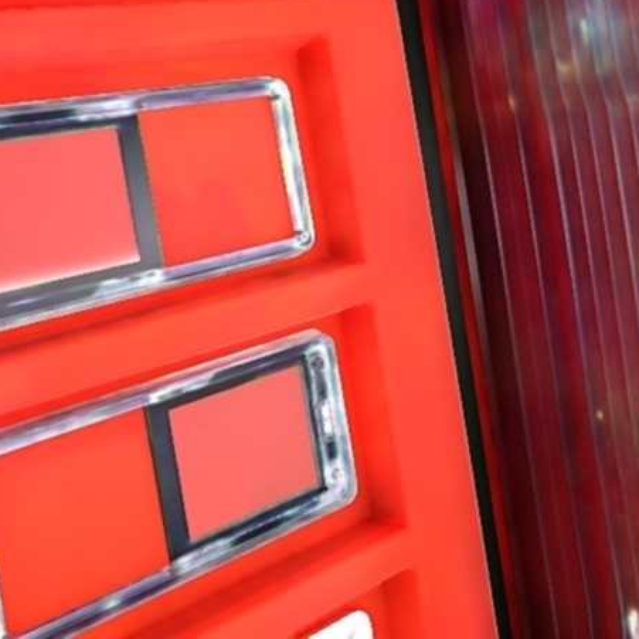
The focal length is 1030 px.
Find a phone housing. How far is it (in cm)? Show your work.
Position in the image: (54, 203)
Opposite edges: (85, 96), (122, 300)
Size in the image = sqrt((122 - 85)^2 + (300 - 96)^2) = 207 px
Real size: about 5.6 cm
Depth = focal length * real size / size in the image = 1030 * 5.6 / 207 = 27.9 cm
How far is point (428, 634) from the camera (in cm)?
32.8
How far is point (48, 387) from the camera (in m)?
0.253
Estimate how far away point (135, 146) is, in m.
0.290
